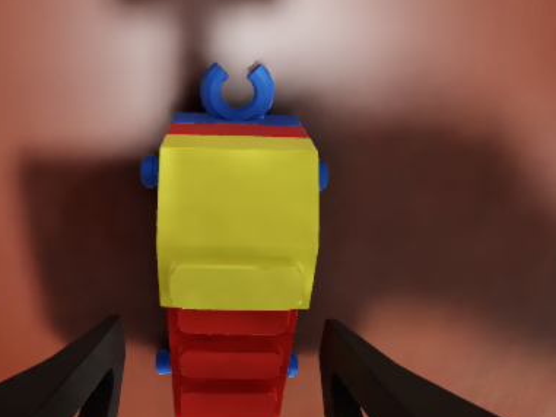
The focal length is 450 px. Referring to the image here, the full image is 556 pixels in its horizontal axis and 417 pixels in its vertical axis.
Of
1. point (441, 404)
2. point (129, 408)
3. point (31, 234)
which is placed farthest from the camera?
point (129, 408)

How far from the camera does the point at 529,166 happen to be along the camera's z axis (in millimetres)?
128

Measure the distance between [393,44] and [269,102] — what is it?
0.036 meters

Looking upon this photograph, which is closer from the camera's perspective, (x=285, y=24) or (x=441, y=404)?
(x=441, y=404)

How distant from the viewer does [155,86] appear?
10.6cm

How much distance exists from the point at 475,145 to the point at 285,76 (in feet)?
0.196

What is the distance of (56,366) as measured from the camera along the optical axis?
0.240ft

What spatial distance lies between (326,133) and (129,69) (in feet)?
0.175

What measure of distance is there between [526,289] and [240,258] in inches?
4.86

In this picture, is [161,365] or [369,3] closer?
[369,3]

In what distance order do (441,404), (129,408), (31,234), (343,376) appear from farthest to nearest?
(129,408)
(31,234)
(343,376)
(441,404)

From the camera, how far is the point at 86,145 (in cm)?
11.0

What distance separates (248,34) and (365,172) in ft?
0.161

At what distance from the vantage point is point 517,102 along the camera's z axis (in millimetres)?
119

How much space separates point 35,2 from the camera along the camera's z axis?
0.302 ft

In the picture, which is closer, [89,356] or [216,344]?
[89,356]

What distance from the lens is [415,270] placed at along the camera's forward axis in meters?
0.140

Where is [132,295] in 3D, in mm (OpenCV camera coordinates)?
(-45, 27, 133)

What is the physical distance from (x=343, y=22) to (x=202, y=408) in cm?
10.8

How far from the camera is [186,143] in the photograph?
0.286 feet

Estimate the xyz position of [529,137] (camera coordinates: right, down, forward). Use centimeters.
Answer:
(7.8, -2.1, 12.4)

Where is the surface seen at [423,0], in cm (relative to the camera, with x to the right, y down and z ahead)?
(3.9, -5.3, 10.4)

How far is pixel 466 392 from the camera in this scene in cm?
17.5
